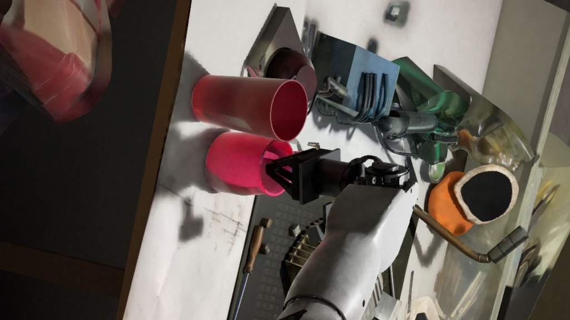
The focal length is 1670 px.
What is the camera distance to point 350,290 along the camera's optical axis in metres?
2.262

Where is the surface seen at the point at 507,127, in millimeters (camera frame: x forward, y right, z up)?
(3178, 424, 62)

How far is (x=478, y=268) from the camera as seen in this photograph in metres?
3.246

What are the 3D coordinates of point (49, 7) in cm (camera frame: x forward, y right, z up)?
(239.3, -33.7, 21.9)

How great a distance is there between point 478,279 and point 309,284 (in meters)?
1.044

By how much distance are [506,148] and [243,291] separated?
2.272 ft

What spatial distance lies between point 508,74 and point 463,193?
28.4cm

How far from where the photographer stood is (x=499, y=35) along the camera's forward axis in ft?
10.977

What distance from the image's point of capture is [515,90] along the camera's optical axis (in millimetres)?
3297

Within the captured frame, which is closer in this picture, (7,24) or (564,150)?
(7,24)

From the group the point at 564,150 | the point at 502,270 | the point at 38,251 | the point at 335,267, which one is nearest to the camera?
the point at 335,267

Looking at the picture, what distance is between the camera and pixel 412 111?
2.976 metres

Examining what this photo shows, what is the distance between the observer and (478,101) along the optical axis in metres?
3.112

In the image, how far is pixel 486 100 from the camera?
313.1cm

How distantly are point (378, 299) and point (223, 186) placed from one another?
0.458 m

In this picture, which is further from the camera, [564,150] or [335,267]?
[564,150]

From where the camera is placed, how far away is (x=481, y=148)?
3210 mm

